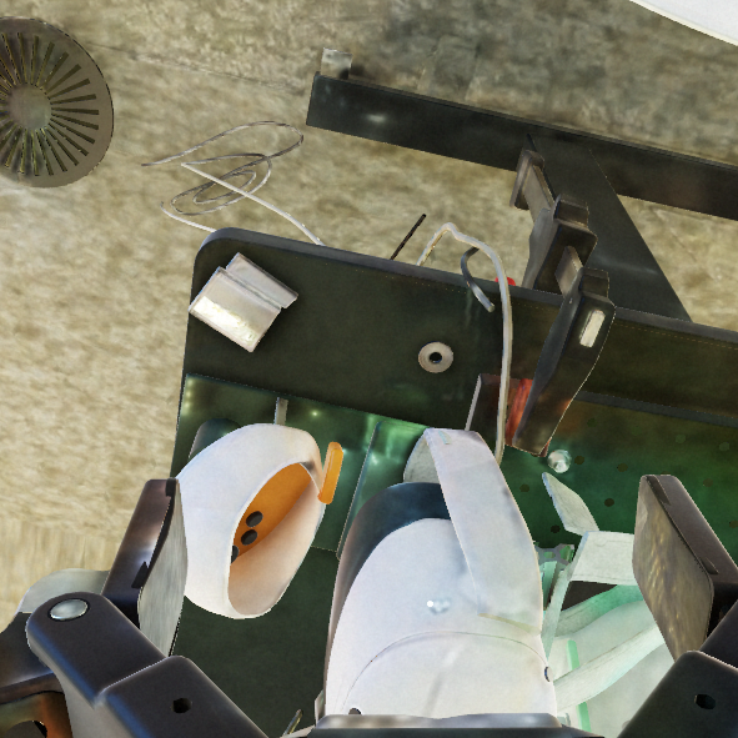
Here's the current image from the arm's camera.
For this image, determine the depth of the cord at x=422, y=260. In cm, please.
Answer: Depth: 59.0 centimetres.
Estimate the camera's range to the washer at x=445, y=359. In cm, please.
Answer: 49.0 centimetres.
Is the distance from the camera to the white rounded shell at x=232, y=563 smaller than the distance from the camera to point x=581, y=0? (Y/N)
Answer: Y.
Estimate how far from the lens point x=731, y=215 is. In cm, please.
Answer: About 114.6 centimetres.
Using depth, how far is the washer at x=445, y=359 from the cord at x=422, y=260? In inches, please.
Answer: Just about 4.8 inches.
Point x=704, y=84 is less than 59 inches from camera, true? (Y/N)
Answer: Y.
